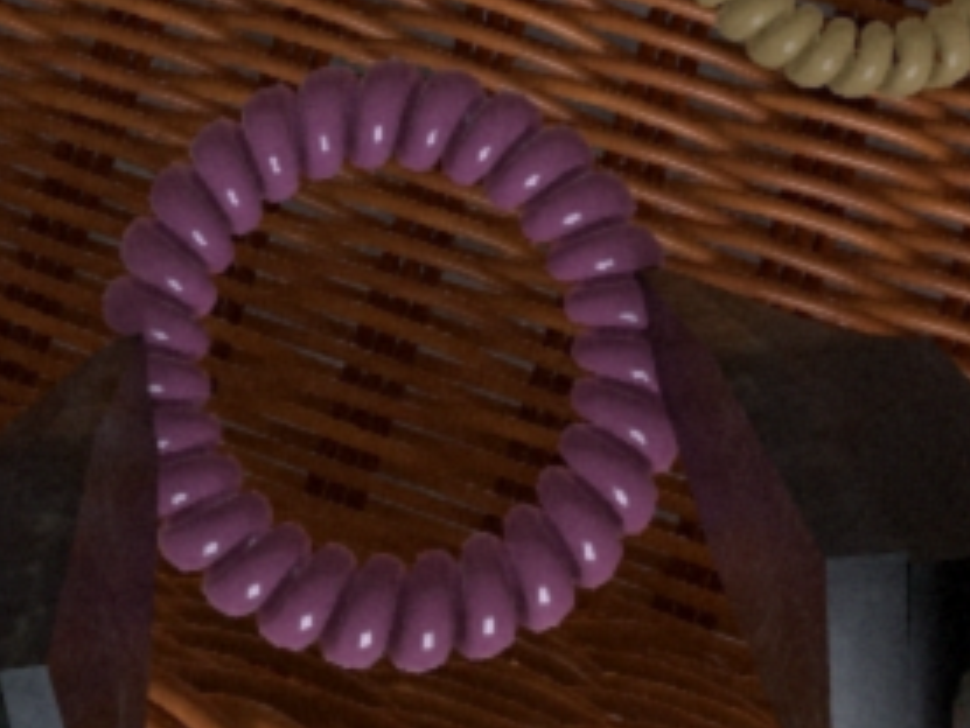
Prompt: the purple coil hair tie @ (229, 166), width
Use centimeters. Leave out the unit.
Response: 4.4

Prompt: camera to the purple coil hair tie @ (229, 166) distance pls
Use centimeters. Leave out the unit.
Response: 13.7

